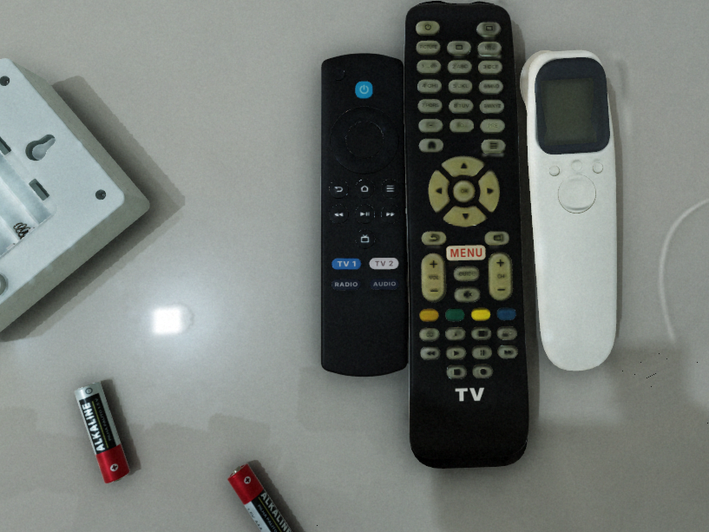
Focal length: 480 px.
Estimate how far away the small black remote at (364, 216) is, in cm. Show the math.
Actual size ≈ 14.3 cm
Edges: (364, 52), (364, 376)
Size in pixels = 376 - 52 = 324 px
Distance = focal length × actual size / size in pixels = 480 × 14.3 / 324 = 21.2 cm
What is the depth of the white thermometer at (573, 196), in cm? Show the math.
Actual size ≈ 13.5 cm
Edges: (561, 51), (588, 369)
Size in pixels = √((588 - 561)² + (369 - 51)²) = 319 px
Distance = focal length × actual size / size in pixels = 480 × 13.5 / 319 = 20.3 cm
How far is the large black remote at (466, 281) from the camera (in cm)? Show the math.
Actual size ≈ 20.7 cm
Edges: (462, 3), (469, 467)
Size in pixels = √((469 - 462)² + (467 - 3)²) = 464 px
Distance = focal length × actual size / size in pixels = 480 × 20.7 / 464 = 21.4 cm
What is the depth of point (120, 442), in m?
0.217
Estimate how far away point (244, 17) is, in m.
0.235
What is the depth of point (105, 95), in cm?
23.1
